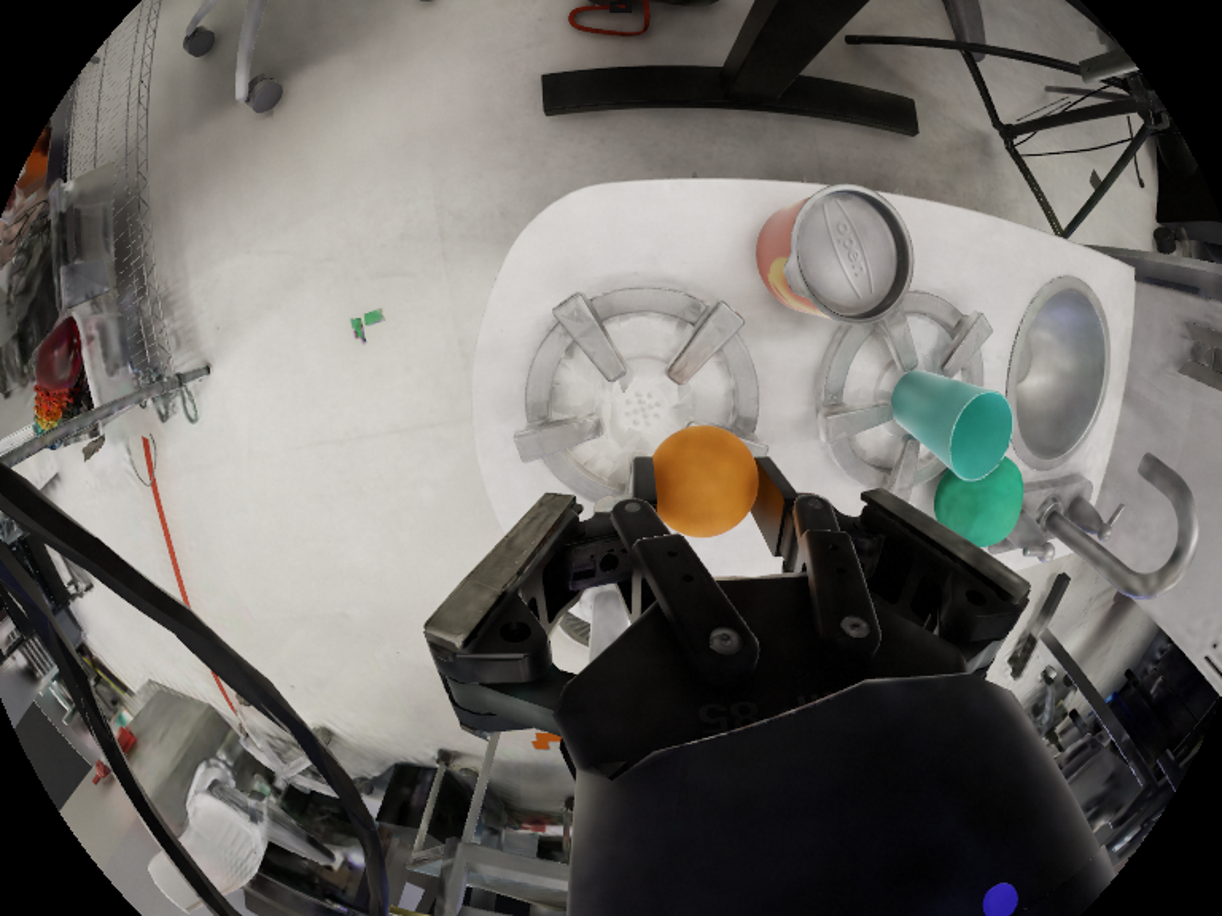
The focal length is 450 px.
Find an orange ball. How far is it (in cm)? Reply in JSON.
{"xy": [710, 490], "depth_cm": 14.7}
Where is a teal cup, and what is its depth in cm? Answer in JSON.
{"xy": [977, 450], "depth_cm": 19.2}
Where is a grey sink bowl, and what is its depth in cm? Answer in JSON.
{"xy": [1070, 369], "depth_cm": 26.0}
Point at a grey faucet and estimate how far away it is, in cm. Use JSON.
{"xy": [1079, 536], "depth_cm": 21.8}
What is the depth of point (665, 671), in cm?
7.3
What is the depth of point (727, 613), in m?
0.078
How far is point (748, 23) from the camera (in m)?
0.319
